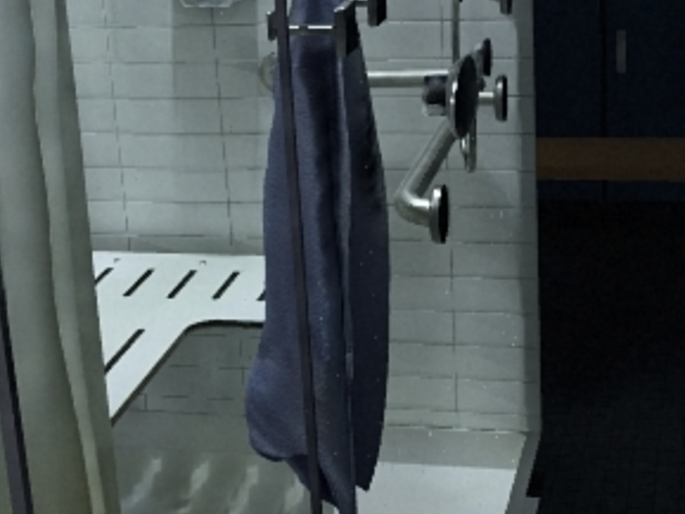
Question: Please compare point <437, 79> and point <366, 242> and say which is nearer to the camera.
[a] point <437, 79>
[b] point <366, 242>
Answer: b

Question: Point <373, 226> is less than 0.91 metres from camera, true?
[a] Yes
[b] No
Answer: b

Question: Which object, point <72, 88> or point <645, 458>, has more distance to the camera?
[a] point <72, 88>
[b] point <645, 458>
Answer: b

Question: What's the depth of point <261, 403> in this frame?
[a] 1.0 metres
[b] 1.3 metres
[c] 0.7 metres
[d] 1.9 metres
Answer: d

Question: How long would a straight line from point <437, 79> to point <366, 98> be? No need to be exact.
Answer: 0.5 metres

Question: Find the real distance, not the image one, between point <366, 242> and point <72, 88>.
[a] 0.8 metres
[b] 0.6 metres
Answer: b

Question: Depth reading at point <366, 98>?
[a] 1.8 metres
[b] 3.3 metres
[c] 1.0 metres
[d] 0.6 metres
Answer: a

